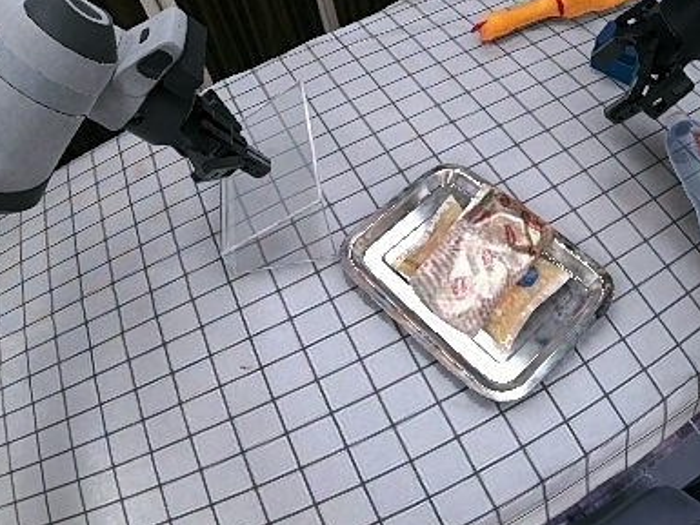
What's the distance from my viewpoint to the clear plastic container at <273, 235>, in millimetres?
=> Around 578 mm.
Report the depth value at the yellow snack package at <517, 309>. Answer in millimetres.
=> I'd estimate 523 mm.
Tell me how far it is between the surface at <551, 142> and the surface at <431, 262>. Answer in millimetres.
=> 250 mm
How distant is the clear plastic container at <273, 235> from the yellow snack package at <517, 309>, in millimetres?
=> 258 mm or so.
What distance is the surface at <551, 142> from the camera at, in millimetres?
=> Roughly 646 mm.
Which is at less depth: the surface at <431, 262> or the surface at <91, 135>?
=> That's the surface at <431, 262>.
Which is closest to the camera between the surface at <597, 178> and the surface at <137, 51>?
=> The surface at <137, 51> is the nearer one.
